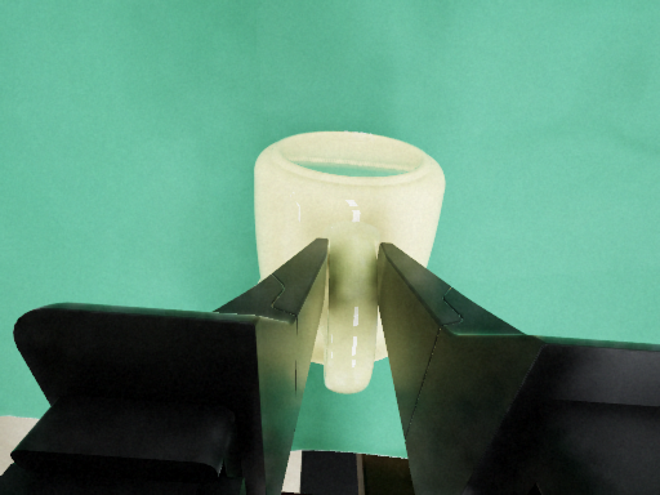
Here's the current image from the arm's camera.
From the look of it, point (52,84) is 21.2 centimeters from the camera.
The depth at point (435,54) is 20.1 centimeters.
The Euclidean distance from point (371,147) to point (197,485) measures 14.6 centimeters.
Between point (322,491) and point (371,147), the one more in the foreground is point (371,147).
The image puts point (148,306) at a depth of 26.3 centimeters.
